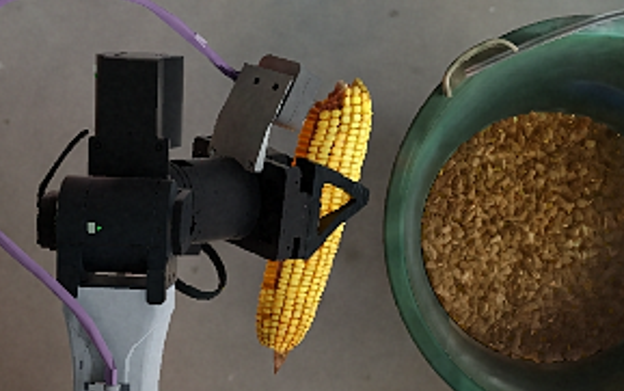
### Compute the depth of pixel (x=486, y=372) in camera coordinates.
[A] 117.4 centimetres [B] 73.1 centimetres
A

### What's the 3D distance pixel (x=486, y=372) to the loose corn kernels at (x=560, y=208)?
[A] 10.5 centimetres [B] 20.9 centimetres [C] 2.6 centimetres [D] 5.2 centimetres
B

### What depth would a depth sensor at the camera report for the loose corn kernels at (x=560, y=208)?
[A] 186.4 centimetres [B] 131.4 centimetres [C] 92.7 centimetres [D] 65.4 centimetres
B

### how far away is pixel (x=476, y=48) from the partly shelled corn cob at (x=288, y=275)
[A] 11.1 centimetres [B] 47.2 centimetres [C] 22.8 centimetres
C

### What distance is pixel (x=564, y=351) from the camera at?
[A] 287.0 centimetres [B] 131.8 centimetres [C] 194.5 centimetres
B

